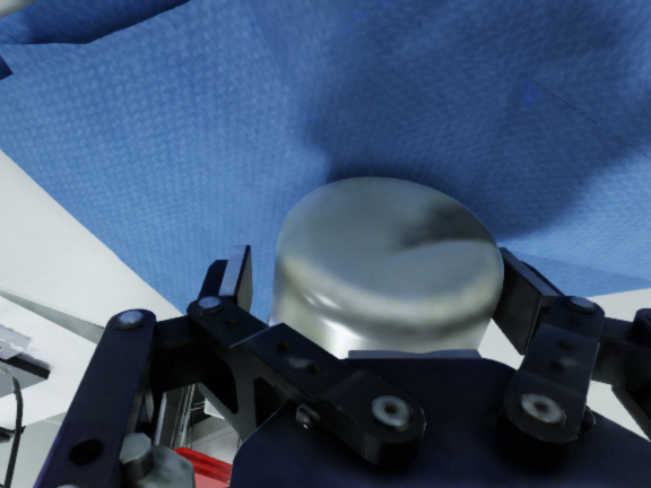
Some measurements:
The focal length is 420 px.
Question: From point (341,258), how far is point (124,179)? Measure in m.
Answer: Close to 0.091 metres.

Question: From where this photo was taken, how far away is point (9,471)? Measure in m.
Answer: Roughly 0.323 metres.

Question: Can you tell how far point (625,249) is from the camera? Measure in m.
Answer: Looks like 0.188 metres.

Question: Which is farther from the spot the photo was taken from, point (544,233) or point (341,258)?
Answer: I think point (544,233).

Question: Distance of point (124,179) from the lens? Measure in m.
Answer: 0.158 metres or so.

